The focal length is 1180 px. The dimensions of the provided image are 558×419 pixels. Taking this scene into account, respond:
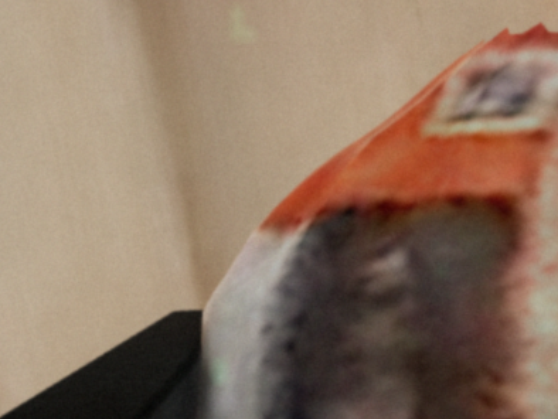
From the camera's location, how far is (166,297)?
0.878 feet

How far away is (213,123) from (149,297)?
0.136 ft

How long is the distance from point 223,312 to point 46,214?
7.17 inches

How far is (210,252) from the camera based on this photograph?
267mm

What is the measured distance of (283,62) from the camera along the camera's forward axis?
10.37 inches

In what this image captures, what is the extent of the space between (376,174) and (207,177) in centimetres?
17.6

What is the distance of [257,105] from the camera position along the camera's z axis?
0.264 metres

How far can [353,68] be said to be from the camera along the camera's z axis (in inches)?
10.36

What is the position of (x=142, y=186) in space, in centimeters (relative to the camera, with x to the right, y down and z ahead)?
(-3.0, -0.5, 26.6)

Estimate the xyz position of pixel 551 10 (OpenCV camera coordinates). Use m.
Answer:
(0.061, -0.045, 0.261)

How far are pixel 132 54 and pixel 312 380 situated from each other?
19.0 cm

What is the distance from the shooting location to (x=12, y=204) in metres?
0.267

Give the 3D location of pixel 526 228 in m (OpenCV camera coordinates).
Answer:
(0.018, 0.001, 0.087)

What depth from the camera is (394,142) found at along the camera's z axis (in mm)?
92

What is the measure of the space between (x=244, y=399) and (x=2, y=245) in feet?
0.630

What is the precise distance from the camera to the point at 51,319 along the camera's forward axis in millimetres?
269

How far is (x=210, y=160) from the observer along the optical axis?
0.870 ft

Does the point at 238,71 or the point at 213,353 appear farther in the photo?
the point at 238,71

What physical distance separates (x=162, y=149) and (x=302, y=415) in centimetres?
18.7
